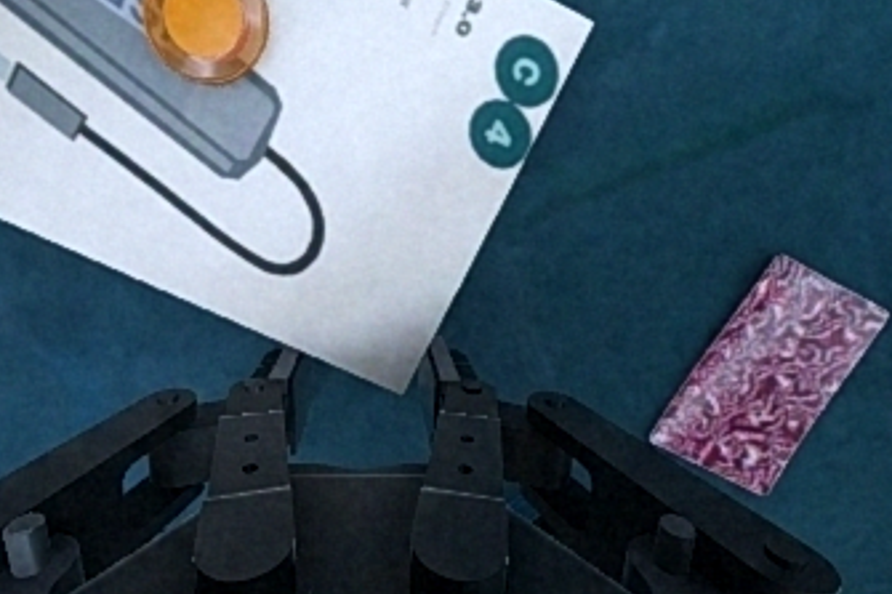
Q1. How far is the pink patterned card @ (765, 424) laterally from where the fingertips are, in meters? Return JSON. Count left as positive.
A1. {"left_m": -0.162}

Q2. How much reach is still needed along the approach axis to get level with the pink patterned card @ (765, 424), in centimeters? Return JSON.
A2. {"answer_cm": 2.7}

